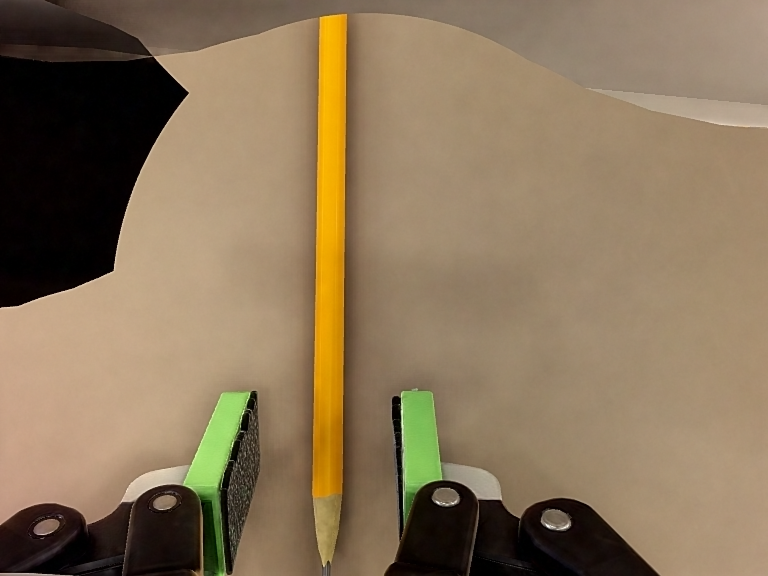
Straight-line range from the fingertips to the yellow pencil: 3.4 inches.
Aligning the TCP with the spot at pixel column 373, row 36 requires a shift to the right.
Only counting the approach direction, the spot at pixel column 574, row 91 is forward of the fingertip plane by 2.1 inches.
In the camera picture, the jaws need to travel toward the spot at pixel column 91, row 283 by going up.
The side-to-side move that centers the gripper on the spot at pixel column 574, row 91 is 2.6 inches to the right.
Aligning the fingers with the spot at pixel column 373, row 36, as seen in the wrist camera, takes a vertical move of 3.5 inches up.
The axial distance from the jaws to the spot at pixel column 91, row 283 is 1.1 inches.
